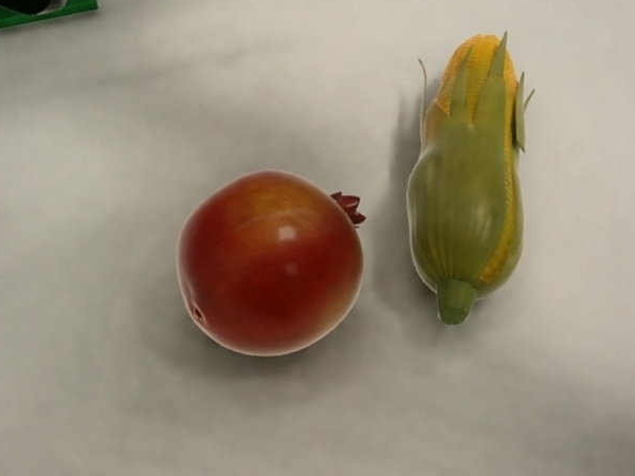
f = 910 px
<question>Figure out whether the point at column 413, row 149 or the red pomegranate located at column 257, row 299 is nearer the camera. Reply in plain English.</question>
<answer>Of the red pomegranate located at column 257, row 299 and the point at column 413, row 149, the lower depth value goes to the red pomegranate located at column 257, row 299.</answer>
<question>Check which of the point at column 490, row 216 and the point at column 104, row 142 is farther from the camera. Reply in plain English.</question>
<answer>Of the point at column 490, row 216 and the point at column 104, row 142, the one sitting further away is the point at column 104, row 142.</answer>
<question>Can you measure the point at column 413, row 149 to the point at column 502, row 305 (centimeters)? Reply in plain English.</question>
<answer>Going straight from the point at column 413, row 149 to the point at column 502, row 305 covers 11.1 cm.</answer>
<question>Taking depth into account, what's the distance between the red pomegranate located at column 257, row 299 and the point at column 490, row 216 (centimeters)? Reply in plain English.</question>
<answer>Straight-line distance, the red pomegranate located at column 257, row 299 to the point at column 490, row 216: 11.0 cm.</answer>
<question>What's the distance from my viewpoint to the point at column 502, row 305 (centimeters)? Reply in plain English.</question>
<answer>The distance from the camera to the point at column 502, row 305 is 41.4 cm.</answer>
